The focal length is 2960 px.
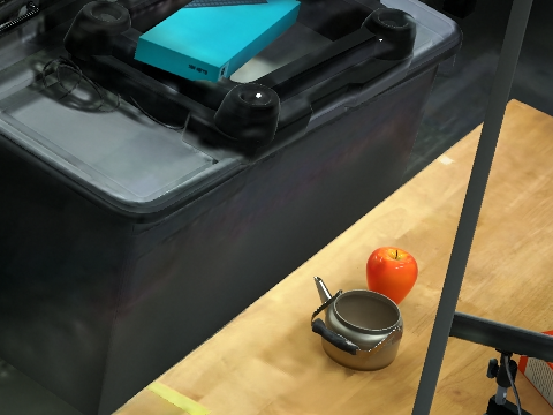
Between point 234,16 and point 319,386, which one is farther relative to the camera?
point 234,16

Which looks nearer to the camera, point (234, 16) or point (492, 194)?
point (492, 194)

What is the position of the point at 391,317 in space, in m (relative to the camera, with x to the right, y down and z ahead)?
(0.166, 0.160, 4.298)

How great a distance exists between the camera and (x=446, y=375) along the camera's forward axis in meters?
4.27

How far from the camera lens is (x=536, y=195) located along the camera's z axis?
4.71 metres

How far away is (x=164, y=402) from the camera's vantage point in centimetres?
410.6

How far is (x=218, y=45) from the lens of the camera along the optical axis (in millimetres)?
5264

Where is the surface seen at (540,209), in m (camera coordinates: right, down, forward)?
(0.417, 0.003, 4.676)

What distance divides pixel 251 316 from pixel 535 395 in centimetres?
42.6

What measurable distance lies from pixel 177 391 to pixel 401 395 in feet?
1.07

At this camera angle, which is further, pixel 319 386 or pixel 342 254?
pixel 342 254

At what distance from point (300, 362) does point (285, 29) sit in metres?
1.40

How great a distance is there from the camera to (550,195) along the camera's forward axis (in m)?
4.71

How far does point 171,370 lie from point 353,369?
266 mm

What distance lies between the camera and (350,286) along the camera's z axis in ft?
14.48

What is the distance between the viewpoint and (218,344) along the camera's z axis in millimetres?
4240

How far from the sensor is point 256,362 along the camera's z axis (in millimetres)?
4219
